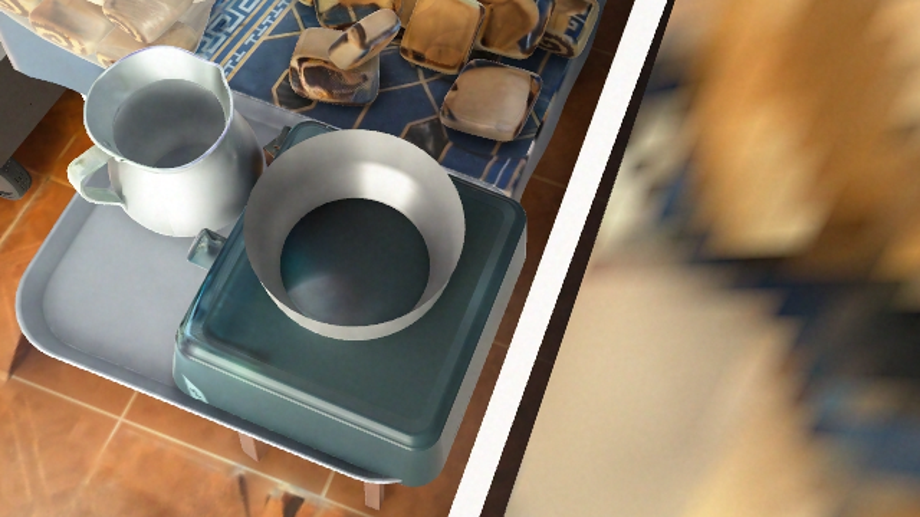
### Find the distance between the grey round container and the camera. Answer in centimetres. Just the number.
89

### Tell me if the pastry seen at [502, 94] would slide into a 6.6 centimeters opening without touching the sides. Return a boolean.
False

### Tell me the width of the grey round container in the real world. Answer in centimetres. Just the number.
21

